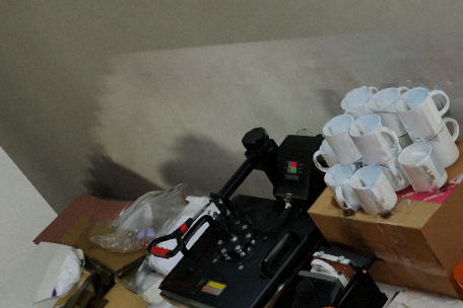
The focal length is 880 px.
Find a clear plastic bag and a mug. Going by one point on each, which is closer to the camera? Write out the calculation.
Clear plastic bag: at (134, 231), depth: about 305.2 cm
Mug: at (427, 165), depth: about 197.5 cm
Depths: 197.5 < 305.2
Closer: mug
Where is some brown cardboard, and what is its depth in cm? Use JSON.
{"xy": [118, 304], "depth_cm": 292.9}
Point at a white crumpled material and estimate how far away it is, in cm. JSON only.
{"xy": [63, 272], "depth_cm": 299.0}
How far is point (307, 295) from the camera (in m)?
2.171
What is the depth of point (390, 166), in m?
2.037
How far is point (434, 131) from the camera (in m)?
2.002
